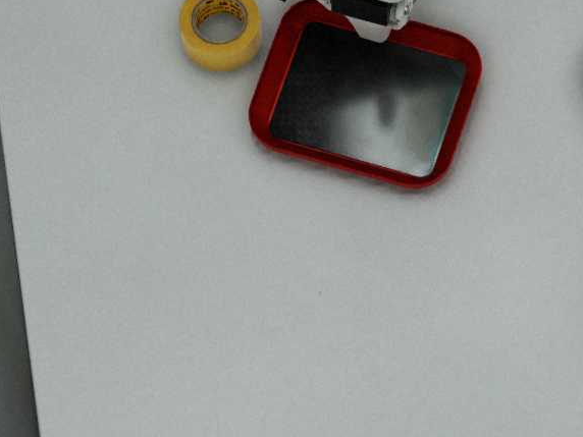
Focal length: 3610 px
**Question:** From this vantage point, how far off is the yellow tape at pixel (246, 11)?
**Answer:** 1.85 m.

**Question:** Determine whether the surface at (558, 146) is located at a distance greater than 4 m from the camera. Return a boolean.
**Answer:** False

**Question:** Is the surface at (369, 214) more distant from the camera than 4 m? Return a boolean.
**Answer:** False

